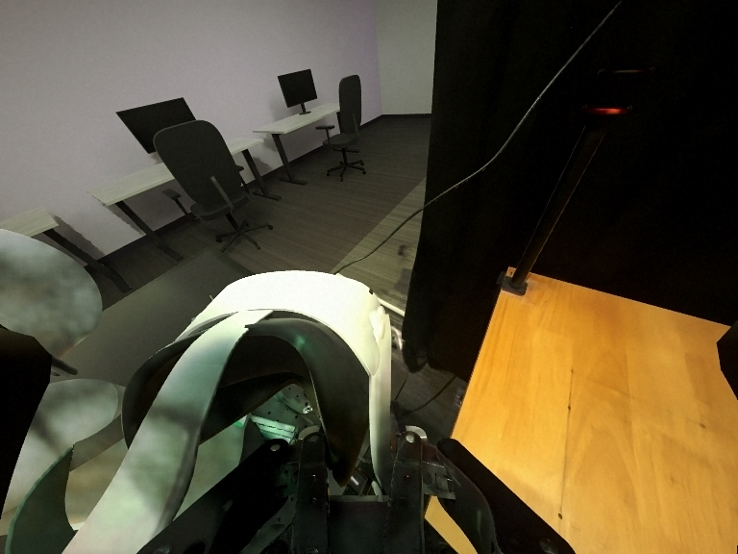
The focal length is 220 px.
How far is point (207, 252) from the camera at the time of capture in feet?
2.77

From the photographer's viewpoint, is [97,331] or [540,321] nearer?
[540,321]

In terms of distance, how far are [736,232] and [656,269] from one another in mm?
103

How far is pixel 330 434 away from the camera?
0.11m

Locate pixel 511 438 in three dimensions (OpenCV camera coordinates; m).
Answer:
(0.221, 0.250, 0.339)

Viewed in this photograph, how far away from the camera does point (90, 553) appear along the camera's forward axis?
0.310ft

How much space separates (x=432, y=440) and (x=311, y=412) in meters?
0.91

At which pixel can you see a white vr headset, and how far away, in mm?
(165, 413), 112 mm

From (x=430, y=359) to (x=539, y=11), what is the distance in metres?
1.30

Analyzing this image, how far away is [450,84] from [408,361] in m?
1.23

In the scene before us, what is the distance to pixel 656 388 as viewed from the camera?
358mm

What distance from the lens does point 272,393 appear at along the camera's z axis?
0.20 metres

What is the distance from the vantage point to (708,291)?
0.42m

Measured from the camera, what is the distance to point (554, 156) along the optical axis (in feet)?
1.35

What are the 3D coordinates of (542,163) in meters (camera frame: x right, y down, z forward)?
(0.343, -0.225, 0.431)

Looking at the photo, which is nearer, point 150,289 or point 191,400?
point 191,400

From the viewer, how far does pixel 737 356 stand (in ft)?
0.03

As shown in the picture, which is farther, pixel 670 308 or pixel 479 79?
pixel 670 308
